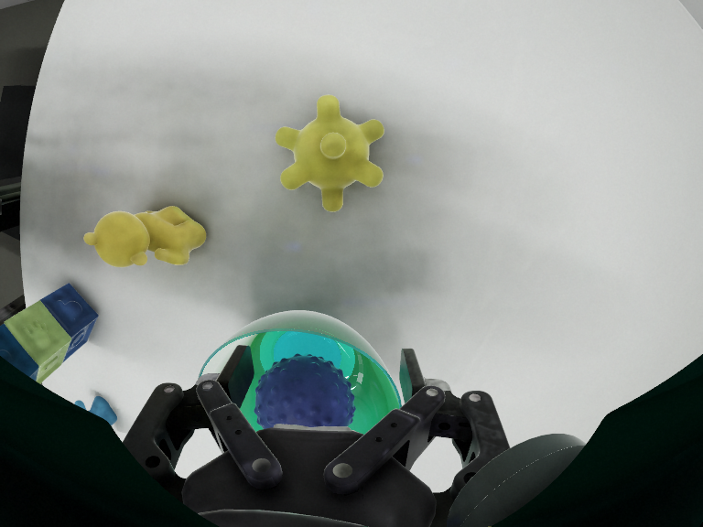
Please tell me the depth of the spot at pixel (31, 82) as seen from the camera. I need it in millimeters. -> 662 mm
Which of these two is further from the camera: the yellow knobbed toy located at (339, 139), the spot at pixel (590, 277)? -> the spot at pixel (590, 277)
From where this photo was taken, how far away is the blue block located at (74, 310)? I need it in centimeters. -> 25.0 cm
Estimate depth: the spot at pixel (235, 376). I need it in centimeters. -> 14.7 cm
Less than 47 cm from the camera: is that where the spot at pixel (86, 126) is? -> yes
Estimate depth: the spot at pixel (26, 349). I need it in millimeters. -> 172 mm
